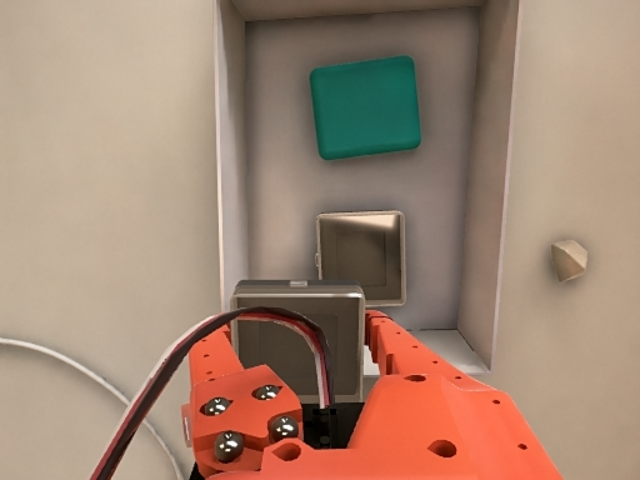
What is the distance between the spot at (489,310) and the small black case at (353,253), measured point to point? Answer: Approximately 6.4 centimeters
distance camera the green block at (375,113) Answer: Approximately 19.9 centimeters
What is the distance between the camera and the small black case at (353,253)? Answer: Approximately 20.8 centimeters
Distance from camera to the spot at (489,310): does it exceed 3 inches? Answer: Yes
